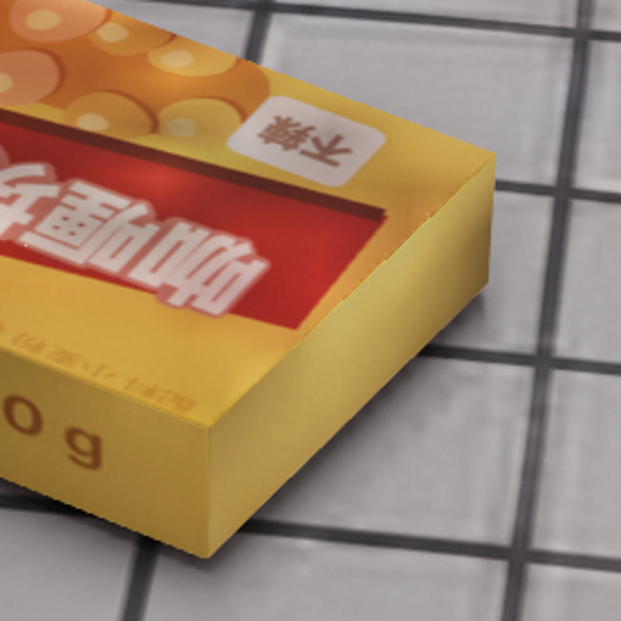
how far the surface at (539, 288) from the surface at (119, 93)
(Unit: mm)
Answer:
64 mm
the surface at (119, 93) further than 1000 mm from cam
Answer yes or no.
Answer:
No
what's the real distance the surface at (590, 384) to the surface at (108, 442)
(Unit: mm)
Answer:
73 mm
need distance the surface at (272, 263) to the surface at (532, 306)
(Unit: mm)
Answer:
49 mm
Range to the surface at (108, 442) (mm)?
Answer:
559 mm
